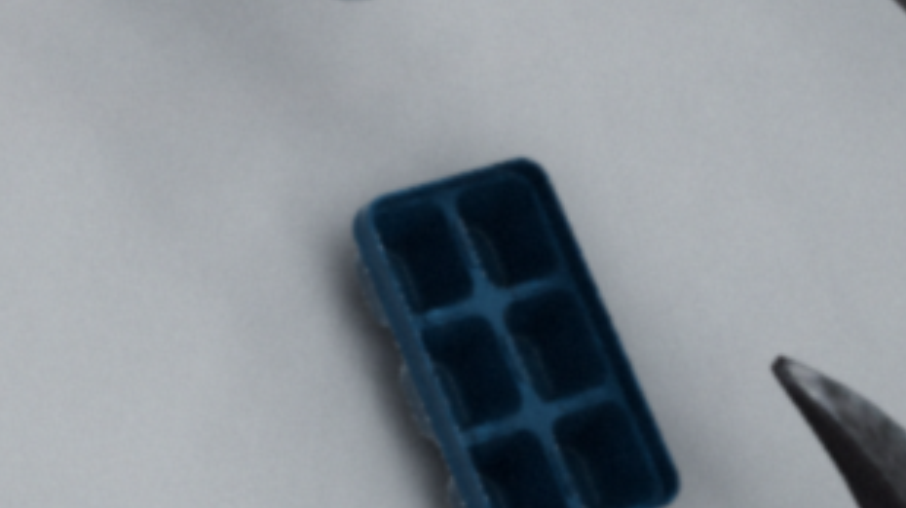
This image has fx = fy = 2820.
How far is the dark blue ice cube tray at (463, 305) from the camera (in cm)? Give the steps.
Physical span ≈ 6.4 cm
Edges: (409, 400), (610, 318)
Span in the image = sqrt((610 - 409)^2 + (400 - 318)^2) = 217 px
Depth = focal length * physical span / span in the image = 2820 * 6.4 / 217 = 83.2 cm
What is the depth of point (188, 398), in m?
0.797
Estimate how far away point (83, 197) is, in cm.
81.0
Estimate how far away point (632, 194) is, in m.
0.885
